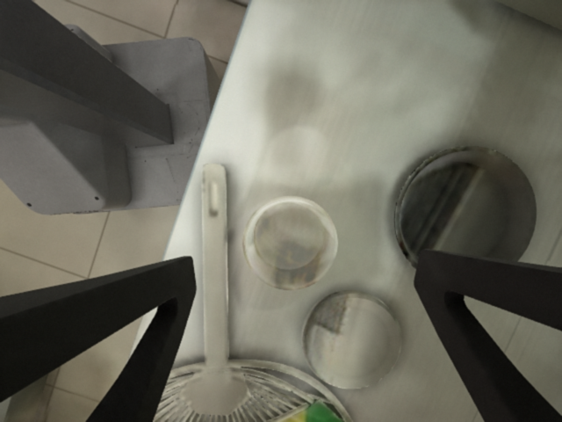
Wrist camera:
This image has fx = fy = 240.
L/R offset from the fingertips to pixel 337,331:
Right by 1.2 inches
pixel 344,329 lateral side vs the fingertips:
Right
vertical aim offset for pixel 344,329, gripper frame:
Down by 3.2 inches
